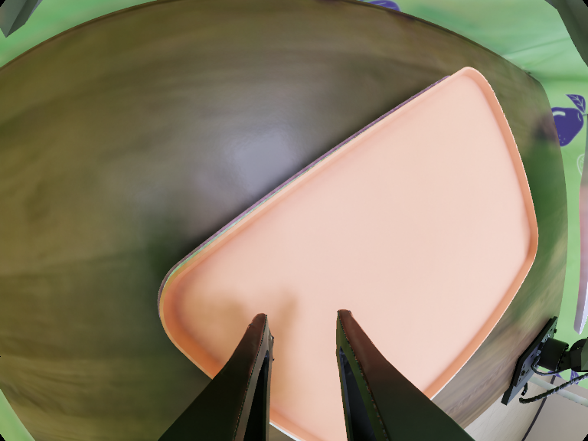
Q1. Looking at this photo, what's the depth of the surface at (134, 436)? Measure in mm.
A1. The camera is 132 mm from the surface at (134, 436).

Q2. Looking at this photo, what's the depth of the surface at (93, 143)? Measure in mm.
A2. The camera is 129 mm from the surface at (93, 143).

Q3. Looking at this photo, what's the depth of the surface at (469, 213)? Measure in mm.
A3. The camera is 165 mm from the surface at (469, 213).

